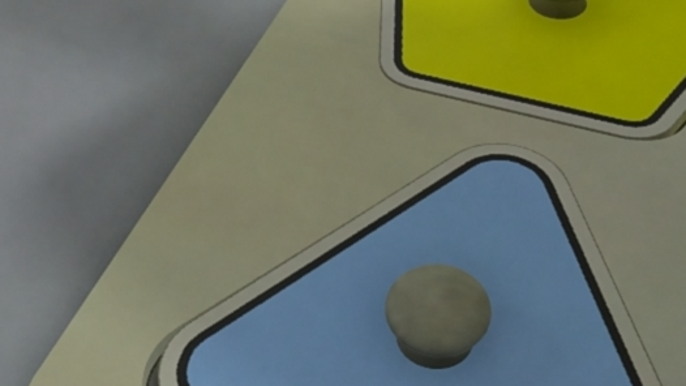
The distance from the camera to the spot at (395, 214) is sixteen centimetres.
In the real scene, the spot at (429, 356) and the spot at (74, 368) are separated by five centimetres, point to point.
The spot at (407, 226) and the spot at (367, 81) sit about three centimetres from each other.
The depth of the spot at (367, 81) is eighteen centimetres.
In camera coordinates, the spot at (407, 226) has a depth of fifteen centimetres.
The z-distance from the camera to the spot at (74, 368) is fourteen centimetres.
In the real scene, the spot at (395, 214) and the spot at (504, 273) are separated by two centimetres, point to point.
